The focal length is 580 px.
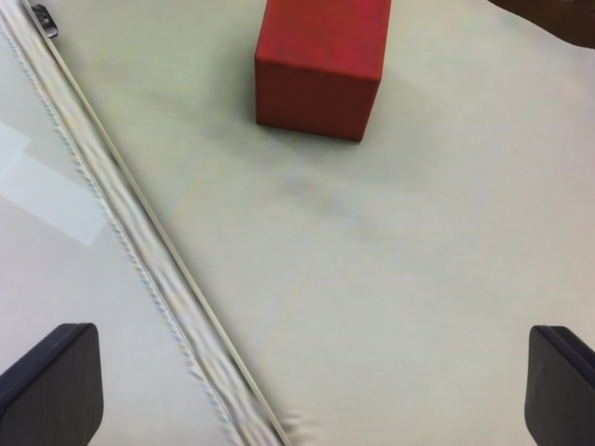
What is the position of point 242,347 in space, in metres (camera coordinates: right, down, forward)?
(-0.022, 0.050, 0.232)

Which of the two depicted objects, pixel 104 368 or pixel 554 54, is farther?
pixel 554 54

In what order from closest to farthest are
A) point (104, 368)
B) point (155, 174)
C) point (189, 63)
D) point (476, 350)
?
point (104, 368), point (476, 350), point (155, 174), point (189, 63)

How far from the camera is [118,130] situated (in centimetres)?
26.4

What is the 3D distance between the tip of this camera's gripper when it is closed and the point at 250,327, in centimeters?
11.0

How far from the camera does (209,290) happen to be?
0.787ft

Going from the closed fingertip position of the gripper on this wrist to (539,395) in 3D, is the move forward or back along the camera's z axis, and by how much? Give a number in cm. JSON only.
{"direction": "back", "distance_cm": 2.2}

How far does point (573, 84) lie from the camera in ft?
0.944

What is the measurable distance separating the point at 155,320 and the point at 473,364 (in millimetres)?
128

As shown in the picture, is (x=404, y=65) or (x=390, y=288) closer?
(x=390, y=288)

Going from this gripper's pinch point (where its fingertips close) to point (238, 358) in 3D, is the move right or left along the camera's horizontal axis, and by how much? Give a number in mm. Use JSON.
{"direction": "left", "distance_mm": 25}

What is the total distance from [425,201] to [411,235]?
0.018m

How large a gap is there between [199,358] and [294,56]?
120 millimetres

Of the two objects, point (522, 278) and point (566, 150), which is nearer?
point (522, 278)

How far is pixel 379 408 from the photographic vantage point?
0.226m

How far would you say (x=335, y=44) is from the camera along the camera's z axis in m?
0.227

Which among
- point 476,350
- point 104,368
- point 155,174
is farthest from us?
point 155,174

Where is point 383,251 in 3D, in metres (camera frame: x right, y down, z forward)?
(0.038, 0.013, 0.250)

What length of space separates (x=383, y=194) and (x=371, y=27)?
7.2 centimetres

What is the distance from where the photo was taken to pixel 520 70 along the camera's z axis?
0.950 feet

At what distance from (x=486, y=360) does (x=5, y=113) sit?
0.226 m

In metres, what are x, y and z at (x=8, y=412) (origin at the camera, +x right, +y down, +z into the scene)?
(-0.040, 0.027, 0.083)

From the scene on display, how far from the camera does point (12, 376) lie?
0.300ft

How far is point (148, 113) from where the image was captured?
0.881ft

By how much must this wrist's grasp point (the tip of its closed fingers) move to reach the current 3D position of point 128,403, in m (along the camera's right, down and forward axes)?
(-0.064, 0.037, 0.082)

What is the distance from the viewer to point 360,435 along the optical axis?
0.222m

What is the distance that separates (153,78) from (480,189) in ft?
0.530
